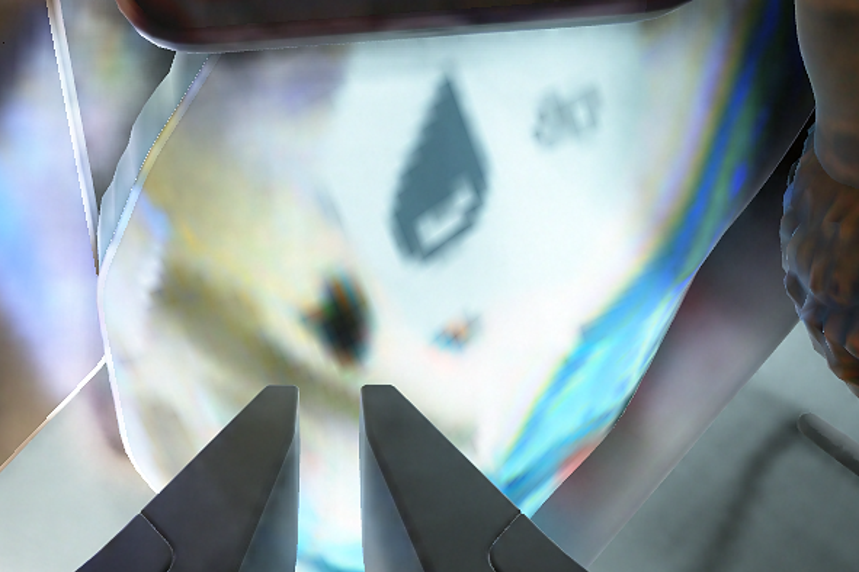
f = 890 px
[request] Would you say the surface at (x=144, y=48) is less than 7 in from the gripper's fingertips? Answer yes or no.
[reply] yes
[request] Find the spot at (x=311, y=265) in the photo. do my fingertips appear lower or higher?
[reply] lower
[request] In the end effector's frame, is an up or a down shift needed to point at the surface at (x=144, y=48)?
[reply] up
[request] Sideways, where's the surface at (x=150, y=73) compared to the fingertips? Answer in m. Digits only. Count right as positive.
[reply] -0.029
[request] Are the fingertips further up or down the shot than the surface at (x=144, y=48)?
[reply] down
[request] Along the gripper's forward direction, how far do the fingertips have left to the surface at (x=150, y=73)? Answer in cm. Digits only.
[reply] 4.9
